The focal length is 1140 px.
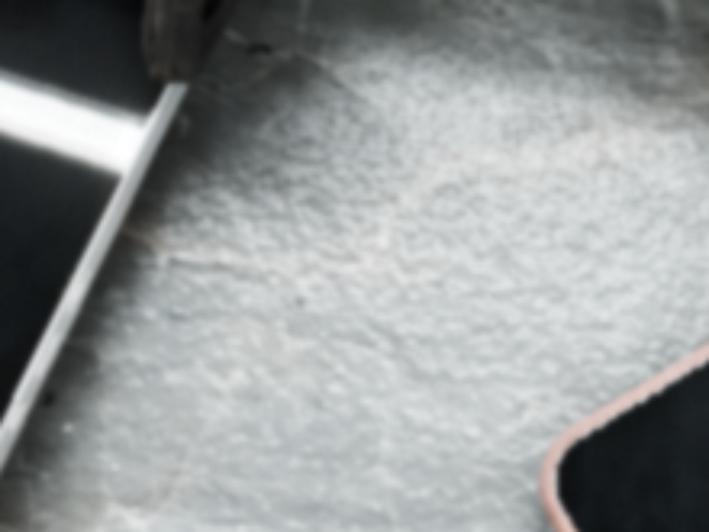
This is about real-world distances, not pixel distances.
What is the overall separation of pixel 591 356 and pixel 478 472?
36mm

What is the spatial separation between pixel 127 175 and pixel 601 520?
123 mm

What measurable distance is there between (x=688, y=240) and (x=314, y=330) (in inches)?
3.46

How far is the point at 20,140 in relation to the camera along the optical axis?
25.1 cm

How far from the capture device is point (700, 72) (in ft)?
0.892

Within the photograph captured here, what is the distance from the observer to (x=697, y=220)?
26.0 cm

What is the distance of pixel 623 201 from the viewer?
0.263 m

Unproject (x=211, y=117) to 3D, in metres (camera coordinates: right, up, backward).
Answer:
(-0.035, 0.037, -0.283)

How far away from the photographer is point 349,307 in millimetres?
262

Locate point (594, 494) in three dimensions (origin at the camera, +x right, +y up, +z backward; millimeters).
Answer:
(49, -47, -231)

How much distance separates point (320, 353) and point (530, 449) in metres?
0.052

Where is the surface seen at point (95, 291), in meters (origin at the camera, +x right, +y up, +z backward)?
(-0.061, -0.006, -0.271)

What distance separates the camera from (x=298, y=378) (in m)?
0.258

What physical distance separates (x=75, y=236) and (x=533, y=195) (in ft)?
0.343

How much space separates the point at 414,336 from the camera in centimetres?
25.8

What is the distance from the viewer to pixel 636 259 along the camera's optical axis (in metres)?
0.258

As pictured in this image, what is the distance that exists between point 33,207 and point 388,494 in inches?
3.86

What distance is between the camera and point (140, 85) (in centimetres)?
25.4
